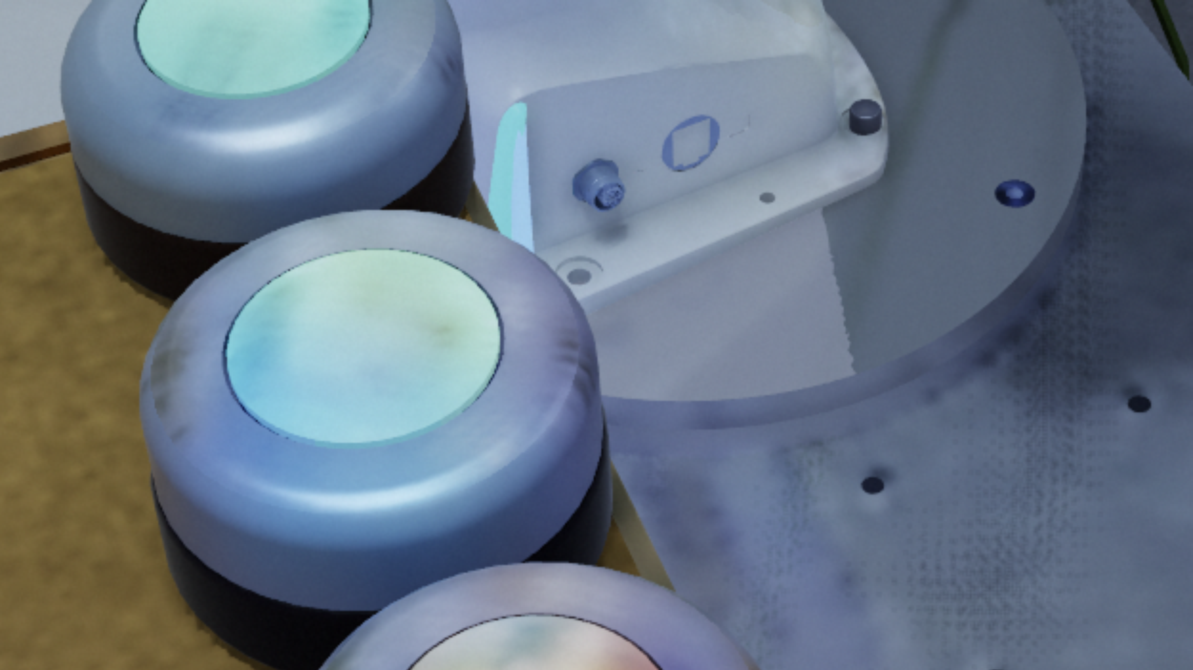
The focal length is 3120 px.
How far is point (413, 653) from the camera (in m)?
0.441
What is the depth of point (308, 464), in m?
0.463
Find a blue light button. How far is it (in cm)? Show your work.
Pixel: (333, 525)
Edge pixels: (154, 510), (593, 335)
Apparent span = √((593 − 154)² + (510 − 335)²) = 473 px
Actual span ≈ 7.3 cm
Distance = focal length × actual span / apparent span = 3120 × 7.3 / 473 = 48.2 cm
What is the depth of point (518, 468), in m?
0.463
